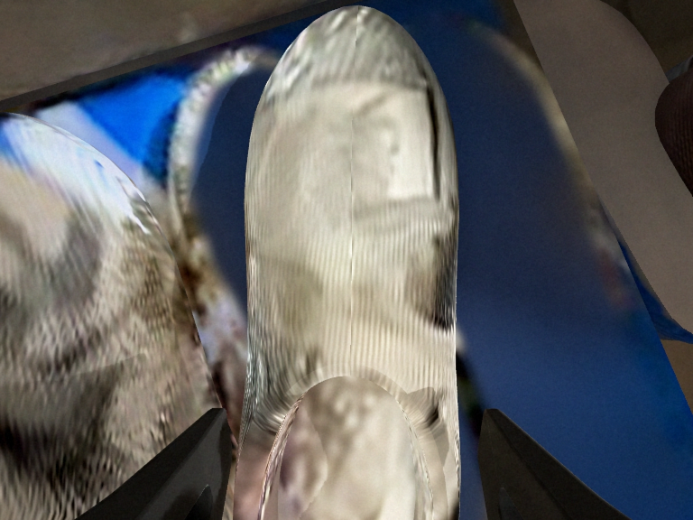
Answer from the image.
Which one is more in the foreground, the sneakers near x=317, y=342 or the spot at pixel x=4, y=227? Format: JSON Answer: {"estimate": "sneakers near x=317, y=342"}
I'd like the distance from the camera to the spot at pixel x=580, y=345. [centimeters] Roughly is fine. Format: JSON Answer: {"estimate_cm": 19}
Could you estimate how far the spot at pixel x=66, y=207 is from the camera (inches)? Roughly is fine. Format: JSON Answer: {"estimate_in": 6}
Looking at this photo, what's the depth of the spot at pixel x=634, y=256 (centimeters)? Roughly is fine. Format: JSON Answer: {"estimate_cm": 26}
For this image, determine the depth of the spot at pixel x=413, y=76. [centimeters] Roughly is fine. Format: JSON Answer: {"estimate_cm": 16}
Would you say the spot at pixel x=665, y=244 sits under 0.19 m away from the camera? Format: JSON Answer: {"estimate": false}
